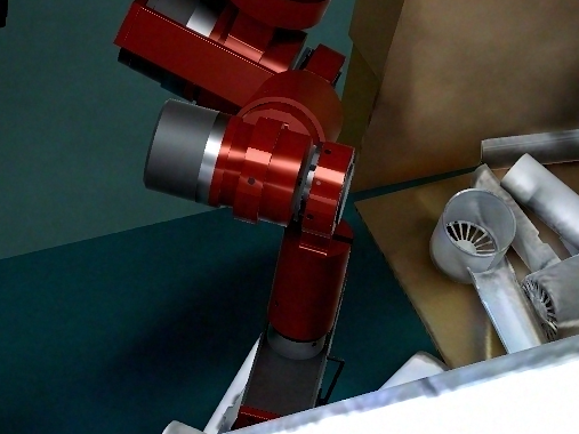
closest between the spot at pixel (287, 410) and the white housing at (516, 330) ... The spot at pixel (287, 410).
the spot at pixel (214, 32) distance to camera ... 1.68m.
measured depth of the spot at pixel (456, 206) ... 1.84m.
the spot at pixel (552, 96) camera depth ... 1.88m.
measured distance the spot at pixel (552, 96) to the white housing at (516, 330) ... 0.19m.
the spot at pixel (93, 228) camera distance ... 2.75m.
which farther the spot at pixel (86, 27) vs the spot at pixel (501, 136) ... The spot at pixel (86, 27).
